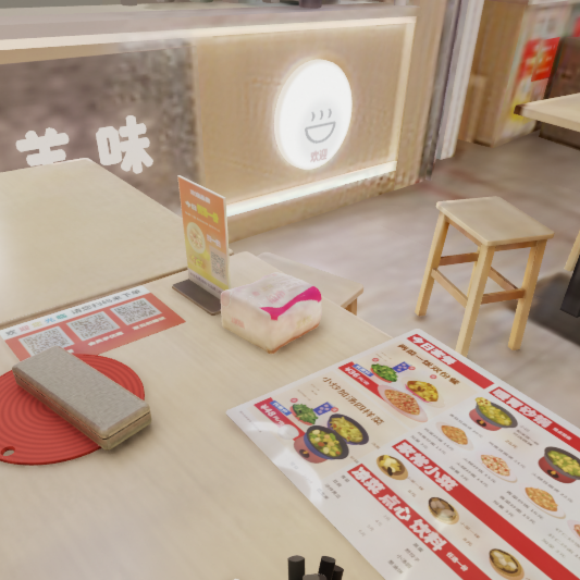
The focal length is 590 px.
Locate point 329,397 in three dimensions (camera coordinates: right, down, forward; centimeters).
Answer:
(4.4, 12.5, 64.3)

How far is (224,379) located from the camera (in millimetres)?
670

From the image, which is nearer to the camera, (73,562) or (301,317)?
(73,562)

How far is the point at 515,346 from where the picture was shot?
2.034m

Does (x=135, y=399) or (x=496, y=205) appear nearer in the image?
(x=135, y=399)

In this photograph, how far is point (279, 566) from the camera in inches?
17.83

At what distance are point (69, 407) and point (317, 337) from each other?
12.32 inches

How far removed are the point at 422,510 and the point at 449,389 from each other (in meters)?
0.190

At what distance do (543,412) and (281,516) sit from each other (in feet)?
1.063

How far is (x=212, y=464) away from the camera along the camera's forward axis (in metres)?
0.552

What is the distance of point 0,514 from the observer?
0.494 meters

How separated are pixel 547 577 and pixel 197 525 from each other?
0.979ft

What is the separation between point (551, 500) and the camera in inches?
20.45

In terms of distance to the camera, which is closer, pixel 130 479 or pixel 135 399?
pixel 130 479

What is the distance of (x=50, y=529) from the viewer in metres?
0.481

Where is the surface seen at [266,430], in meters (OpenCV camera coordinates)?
(-0.025, 0.150, 0.594)

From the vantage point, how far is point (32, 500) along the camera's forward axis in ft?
1.670

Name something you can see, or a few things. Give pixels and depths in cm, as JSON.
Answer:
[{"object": "white tissue pack", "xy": [288, 309], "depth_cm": 72.1}, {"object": "grey glasses case", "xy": [61, 383], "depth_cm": 60.9}]
